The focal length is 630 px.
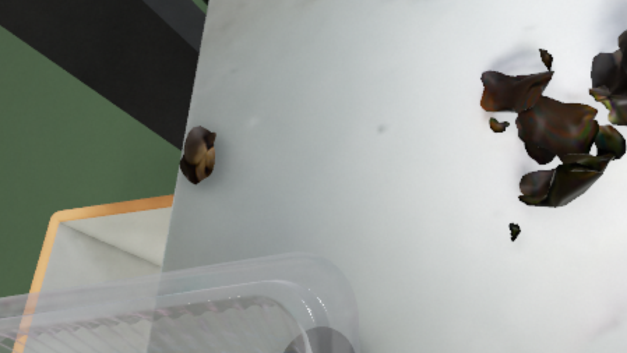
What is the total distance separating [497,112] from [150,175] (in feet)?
4.28

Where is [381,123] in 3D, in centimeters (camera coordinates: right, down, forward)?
(3.8, -3.0, 34.7)

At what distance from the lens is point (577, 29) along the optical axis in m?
0.32

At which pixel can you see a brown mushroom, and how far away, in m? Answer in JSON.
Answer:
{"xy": [198, 161], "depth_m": 0.381}

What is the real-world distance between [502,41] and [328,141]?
4.36 inches

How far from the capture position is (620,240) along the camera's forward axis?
0.27 m

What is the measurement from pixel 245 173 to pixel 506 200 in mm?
153

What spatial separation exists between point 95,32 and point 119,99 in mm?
124

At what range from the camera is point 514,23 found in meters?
0.33

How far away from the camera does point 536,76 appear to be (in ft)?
1.00

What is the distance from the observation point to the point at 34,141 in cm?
176.9

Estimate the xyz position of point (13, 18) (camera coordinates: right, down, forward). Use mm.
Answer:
(-340, -182, 730)

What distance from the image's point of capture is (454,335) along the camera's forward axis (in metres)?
0.29

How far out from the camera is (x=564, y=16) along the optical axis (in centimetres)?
32.2

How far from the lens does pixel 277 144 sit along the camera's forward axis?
0.37 meters
